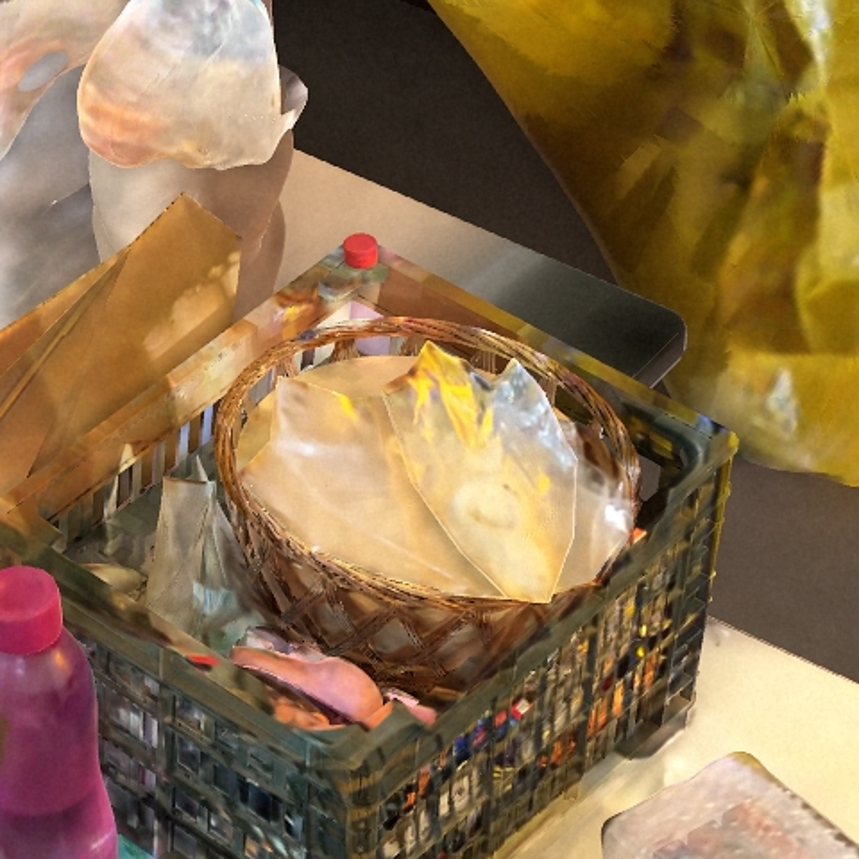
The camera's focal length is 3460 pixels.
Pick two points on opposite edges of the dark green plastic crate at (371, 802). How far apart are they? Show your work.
Physical size: about 44.5 cm
Edges: (121, 787), (656, 390)
Size in pixels = sqrt((656 - 121)^2 + (787 - 390)^2) = 666 px
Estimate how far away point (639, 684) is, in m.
2.312
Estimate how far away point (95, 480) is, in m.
2.326
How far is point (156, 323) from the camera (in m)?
2.460
